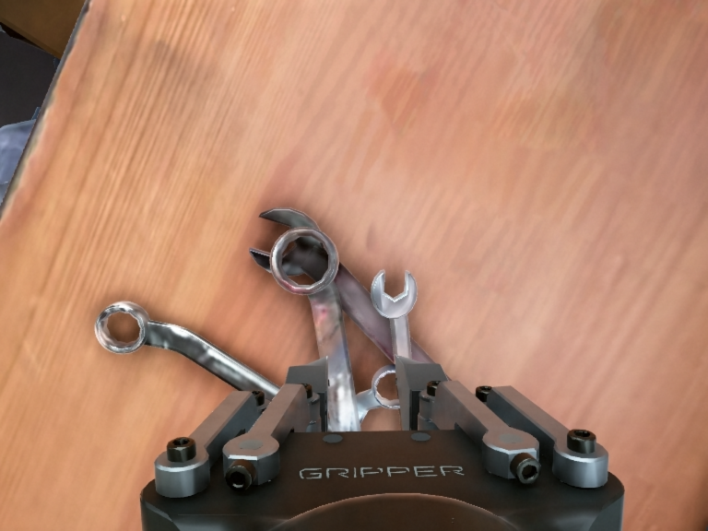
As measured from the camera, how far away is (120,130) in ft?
0.86

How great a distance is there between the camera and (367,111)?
10.35 inches

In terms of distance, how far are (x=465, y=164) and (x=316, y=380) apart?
131mm

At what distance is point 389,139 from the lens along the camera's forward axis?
0.27 m

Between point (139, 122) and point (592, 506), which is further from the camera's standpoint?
point (139, 122)

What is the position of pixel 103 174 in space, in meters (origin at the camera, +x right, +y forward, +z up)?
(-0.109, 0.263, 0.040)

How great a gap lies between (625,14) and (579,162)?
0.07 metres

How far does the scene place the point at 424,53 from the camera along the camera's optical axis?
0.26 metres

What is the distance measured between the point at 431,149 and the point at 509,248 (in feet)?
0.19

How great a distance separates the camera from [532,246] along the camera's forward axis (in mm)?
274

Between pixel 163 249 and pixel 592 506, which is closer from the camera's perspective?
pixel 592 506

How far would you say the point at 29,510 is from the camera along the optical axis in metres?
0.28

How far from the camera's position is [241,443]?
12.0 cm

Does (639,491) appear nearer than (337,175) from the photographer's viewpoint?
No

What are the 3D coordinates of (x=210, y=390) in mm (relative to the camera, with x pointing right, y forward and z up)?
(-66, 279, -58)

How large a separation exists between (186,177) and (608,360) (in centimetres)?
21.1

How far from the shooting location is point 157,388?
0.28 m
